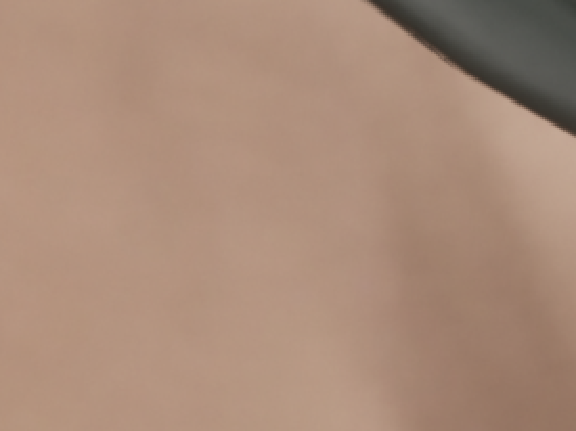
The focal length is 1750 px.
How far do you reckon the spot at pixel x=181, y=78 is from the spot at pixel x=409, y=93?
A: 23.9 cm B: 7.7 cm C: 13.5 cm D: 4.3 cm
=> B
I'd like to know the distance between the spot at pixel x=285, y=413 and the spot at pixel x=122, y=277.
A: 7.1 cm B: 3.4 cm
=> A
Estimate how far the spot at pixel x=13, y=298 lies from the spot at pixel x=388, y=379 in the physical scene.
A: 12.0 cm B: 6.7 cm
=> A
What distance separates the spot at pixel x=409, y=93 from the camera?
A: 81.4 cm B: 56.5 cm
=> B
